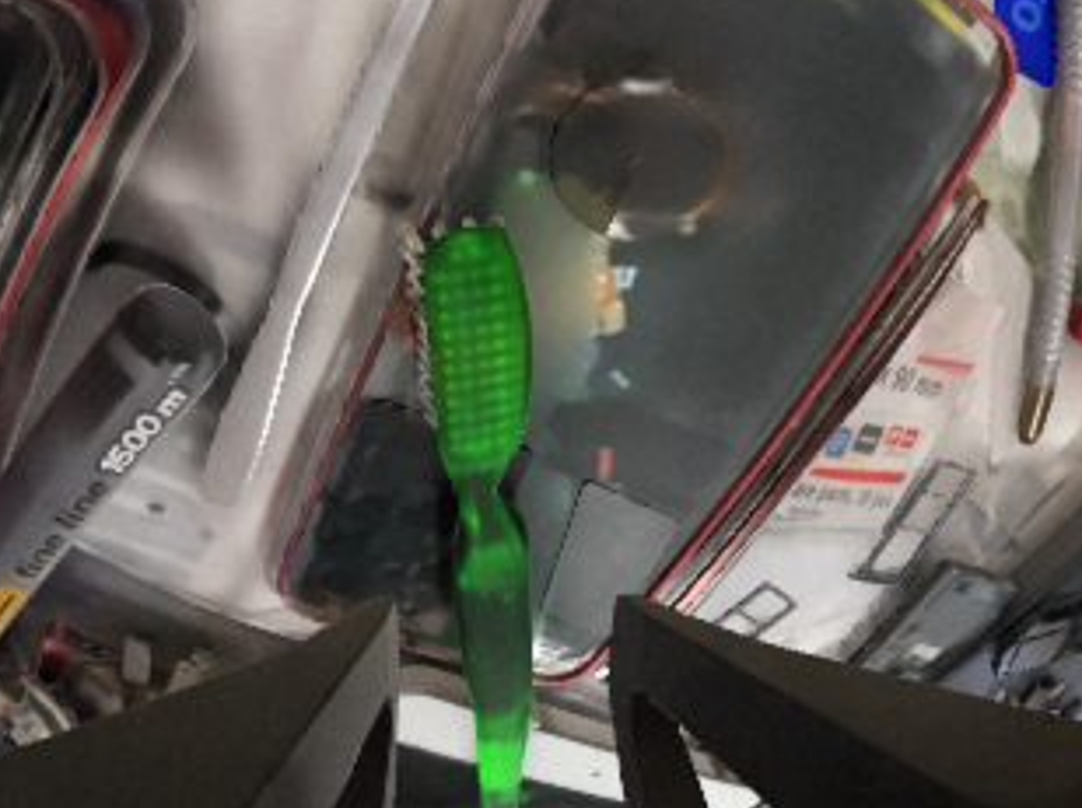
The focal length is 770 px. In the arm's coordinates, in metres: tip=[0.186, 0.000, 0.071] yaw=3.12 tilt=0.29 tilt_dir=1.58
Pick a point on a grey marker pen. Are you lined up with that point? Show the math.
Grey marker pen: pixel (43, 477)
Where the gripper would land: (493, 485)
Error right in the image ≈ -0.076 m
Error up in the image ≈ 0.009 m
Image right, in the arm's axes = (cos(yaw), sin(yaw)) = (cos(3.12), sin(3.12)) = (-1.000, 0.022)
Image up, in the arm's axes = (-sin(yaw), cos(yaw)) = (-0.022, -1.000)
Move = error right × image right + error up × image up = -0.076 × (-1.000, 0.022) + 0.009 × (-0.022, -1.000) = (0.076, -0.011) m
New position = tip + move = (0.186, 0.000) + (0.076, -0.011) = (0.262, -0.011) m
Distance to move = √(0.076² + (-0.011)²) = 0.077 m
Lined up (within 0.02 m)? 0.077 ≥ 0.02, so no
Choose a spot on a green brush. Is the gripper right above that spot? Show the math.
Green brush: pixel (488, 365)
Where the gripper would land: (493, 485)
Error right in the image ≈ -0.002 m
Error up in the image ≈ 0.025 m
Image right, in the arm's axes = (cos(yaw), sin(yaw)) = (cos(3.12), sin(3.12)) = (-1.000, 0.022)
Image up, in the arm's axes = (-sin(yaw), cos(yaw)) = (-0.022, -1.000)
Move = error right × image right + error up × image up = -0.002 × (-1.000, 0.022) + 0.025 × (-0.022, -1.000) = (0.001, -0.025) m
New position = tip + move = (0.186, 0.000) + (0.001, -0.025) = (0.187, -0.025) m
Distance to move = √(0.001² + (-0.025)²) = 0.025 m
Lined up (within 0.02 m)? 0.025 ≥ 0.02, so no
